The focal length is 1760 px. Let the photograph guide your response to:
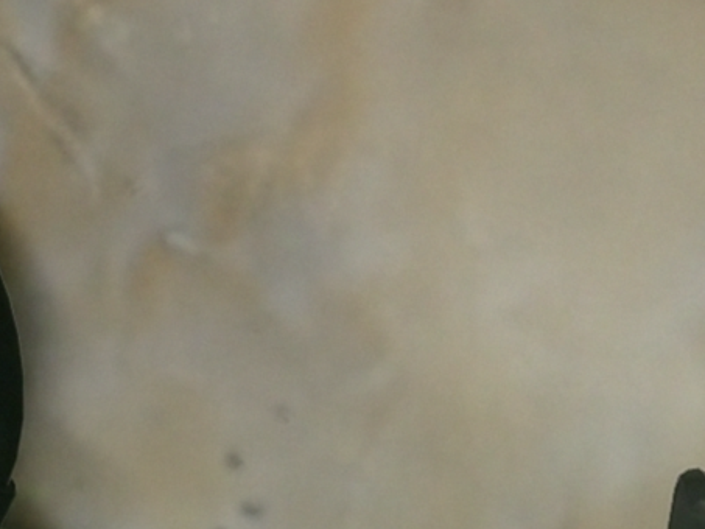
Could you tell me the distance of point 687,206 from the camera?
236 millimetres

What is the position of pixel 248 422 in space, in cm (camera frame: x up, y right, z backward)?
(-2.2, -1.5, -24.8)

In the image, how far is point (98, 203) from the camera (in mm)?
244

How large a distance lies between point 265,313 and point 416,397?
0.024 meters

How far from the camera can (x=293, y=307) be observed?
9.60 inches

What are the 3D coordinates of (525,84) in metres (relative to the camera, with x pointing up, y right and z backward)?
(0.024, 0.023, -0.235)

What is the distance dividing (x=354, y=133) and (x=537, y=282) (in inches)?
1.27

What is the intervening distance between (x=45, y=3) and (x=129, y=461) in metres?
0.065

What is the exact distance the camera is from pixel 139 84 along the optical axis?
9.46 inches

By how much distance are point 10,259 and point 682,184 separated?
93mm

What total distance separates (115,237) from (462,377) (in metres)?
0.052

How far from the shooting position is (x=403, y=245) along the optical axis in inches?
9.48

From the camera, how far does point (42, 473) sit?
25.2 cm

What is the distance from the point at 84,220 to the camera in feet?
0.803

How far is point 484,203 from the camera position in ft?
0.783

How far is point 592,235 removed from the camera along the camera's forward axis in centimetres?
23.8

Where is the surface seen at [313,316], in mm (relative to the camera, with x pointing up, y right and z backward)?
(-7, -5, -244)

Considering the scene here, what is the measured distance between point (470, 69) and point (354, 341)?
0.134 ft
